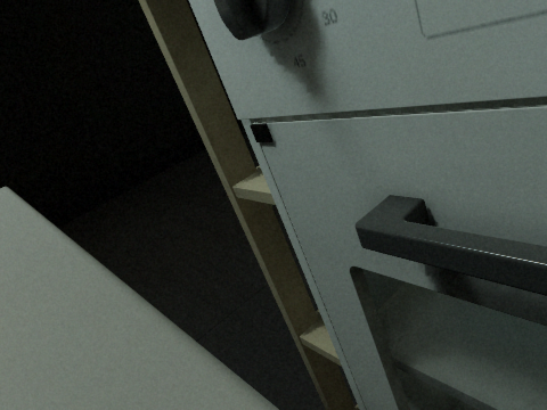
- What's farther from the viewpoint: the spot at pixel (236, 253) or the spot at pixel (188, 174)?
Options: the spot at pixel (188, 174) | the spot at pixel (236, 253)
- the spot at pixel (188, 174)
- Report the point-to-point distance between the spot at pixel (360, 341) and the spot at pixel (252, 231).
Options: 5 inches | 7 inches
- 5 inches
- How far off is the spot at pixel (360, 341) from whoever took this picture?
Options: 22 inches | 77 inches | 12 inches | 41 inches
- 12 inches
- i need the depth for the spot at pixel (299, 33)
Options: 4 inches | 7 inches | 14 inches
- 7 inches
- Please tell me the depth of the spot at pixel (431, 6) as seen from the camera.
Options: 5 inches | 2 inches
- 5 inches
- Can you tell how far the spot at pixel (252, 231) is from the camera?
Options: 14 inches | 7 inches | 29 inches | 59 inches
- 14 inches
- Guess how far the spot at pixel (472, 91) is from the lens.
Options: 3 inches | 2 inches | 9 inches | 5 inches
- 5 inches
